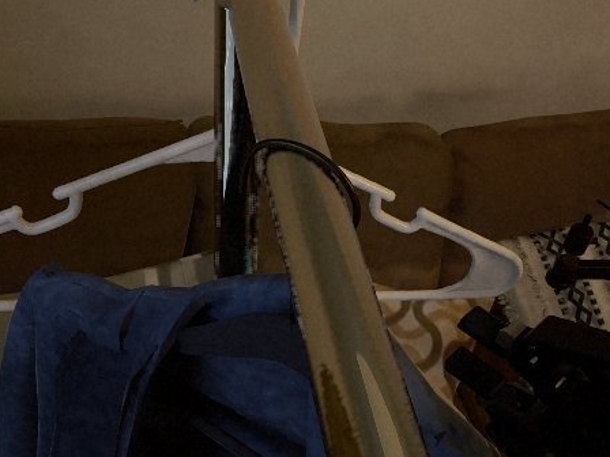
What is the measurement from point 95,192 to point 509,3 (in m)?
1.077

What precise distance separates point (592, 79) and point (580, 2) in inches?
9.95

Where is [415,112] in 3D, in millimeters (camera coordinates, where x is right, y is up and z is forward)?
(293, 307, 2025)

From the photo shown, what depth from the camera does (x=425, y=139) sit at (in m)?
1.657

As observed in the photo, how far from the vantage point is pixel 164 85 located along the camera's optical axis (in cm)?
182.9

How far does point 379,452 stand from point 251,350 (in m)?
0.157

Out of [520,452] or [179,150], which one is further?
[520,452]

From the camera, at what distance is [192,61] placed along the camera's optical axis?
1.804 meters

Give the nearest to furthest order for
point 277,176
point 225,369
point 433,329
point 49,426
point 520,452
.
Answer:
point 277,176 < point 225,369 < point 49,426 < point 520,452 < point 433,329

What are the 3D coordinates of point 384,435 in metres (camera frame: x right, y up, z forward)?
(0.017, -0.044, 0.161)

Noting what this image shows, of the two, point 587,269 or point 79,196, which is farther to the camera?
point 587,269

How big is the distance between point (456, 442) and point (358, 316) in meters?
0.101

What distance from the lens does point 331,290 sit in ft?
0.632

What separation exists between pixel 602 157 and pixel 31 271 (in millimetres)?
1228

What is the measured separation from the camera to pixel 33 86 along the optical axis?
176.8 centimetres

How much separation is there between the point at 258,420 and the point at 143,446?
120 millimetres

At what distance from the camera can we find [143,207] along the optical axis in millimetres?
1548

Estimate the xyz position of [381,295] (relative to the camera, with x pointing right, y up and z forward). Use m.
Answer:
(0.052, -0.045, 0.514)

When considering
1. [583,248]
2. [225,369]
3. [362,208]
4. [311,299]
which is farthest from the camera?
[362,208]

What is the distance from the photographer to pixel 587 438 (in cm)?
44.1

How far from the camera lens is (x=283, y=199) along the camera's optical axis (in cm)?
22.4

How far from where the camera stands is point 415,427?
167 mm

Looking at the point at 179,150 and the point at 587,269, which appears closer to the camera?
the point at 179,150
